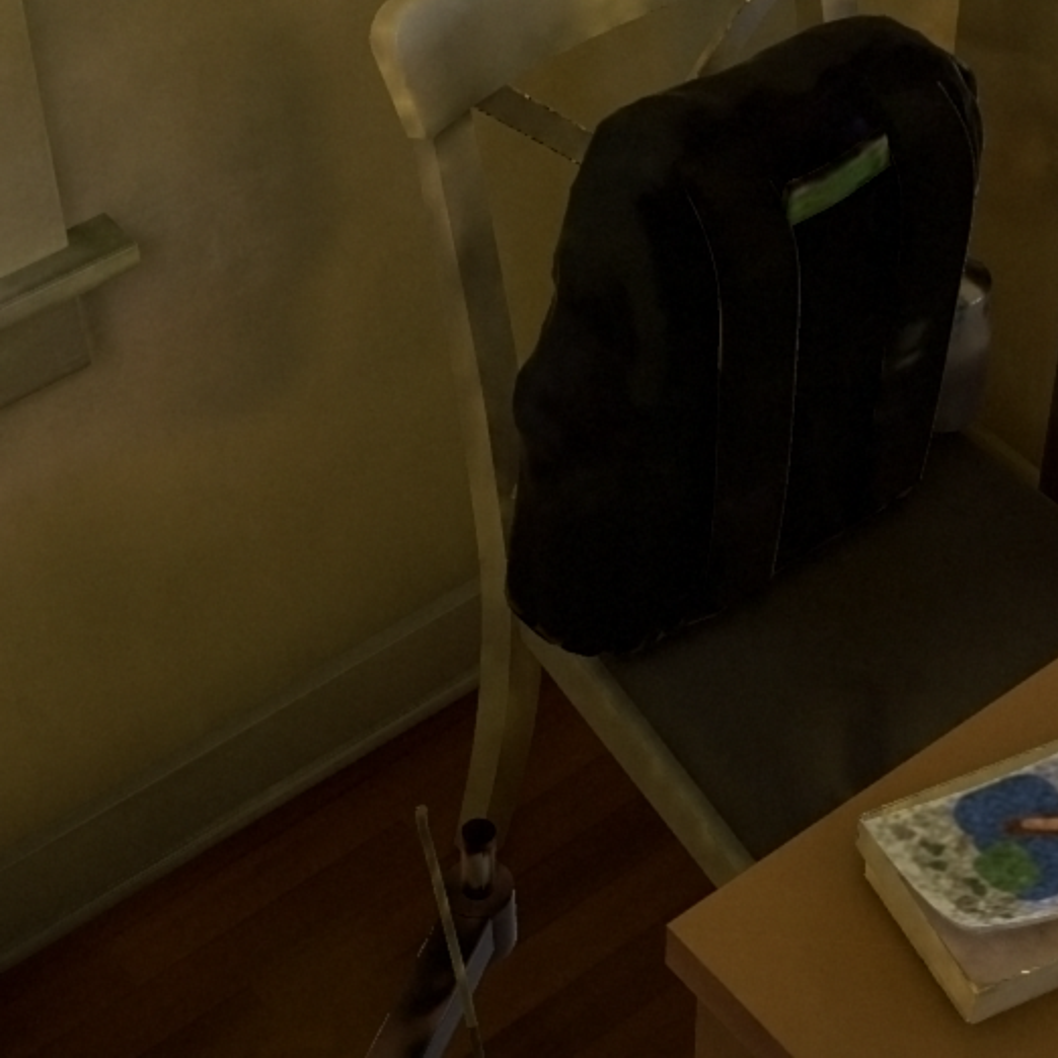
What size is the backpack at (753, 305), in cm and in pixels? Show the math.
Actual size ≈ 38.4 cm
Endpoints: (741, 595), (765, 49)
Apparent size = sqrt((765 - 741)^2 + (595 - 49)^2) = 547 px
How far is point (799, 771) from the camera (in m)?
1.784
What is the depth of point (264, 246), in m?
1.985
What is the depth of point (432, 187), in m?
1.777
